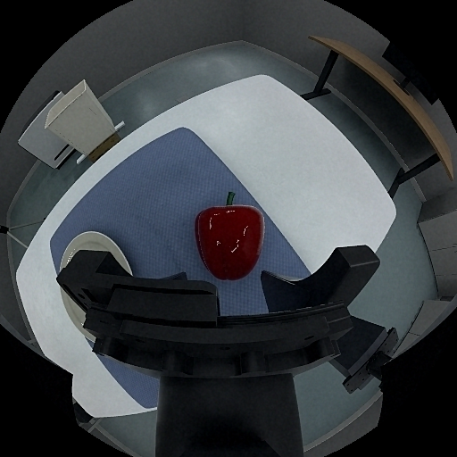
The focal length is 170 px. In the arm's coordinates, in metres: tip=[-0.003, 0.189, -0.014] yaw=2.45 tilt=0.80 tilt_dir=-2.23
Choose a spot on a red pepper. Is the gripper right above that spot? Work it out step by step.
Red pepper: pixel (226, 231)
Spot straight below the gripper: (224, 273)
Gap right in the picture: about 0.003 m
Gap up in the picture: about 0.043 m
Picture right, in the arm's axes = (cos(yaw), sin(yaw)) = (cos(2.45), sin(2.45)) = (-0.770, 0.638)
Picture up, in the arm's axes = (-sin(yaw), cos(yaw)) = (-0.638, -0.770)
Move = gap right * picture right + gap up * picture up = 0.003 * (-0.770, 0.638) + 0.043 * (-0.638, -0.770) = (-0.030, -0.031) m
New position = tip + move = (-0.003, 0.189) + (-0.030, -0.031) = (-0.033, 0.158) m
Length of the move = sqrt((-0.030)^2 + (-0.031)^2) = 0.043 m
Lined up (within 0.02 m)? 0.043 >= 0.02, so no
